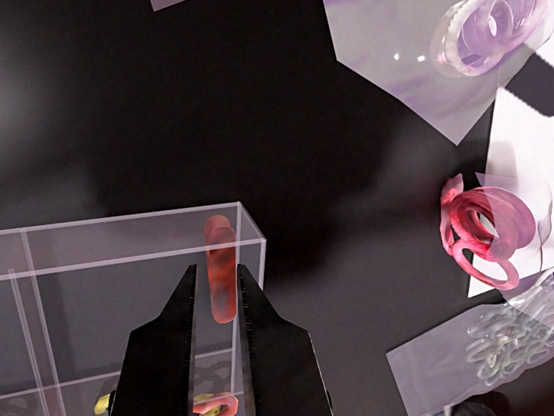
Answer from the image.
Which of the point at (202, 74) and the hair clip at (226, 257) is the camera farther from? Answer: hair clip at (226, 257)
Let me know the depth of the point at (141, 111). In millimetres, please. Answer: 110
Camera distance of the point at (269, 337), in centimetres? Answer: 8.7
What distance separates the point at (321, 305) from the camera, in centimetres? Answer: 17.8
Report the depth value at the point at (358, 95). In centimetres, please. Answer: 13.6
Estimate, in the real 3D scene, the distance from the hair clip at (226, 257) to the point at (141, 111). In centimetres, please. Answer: 5.4
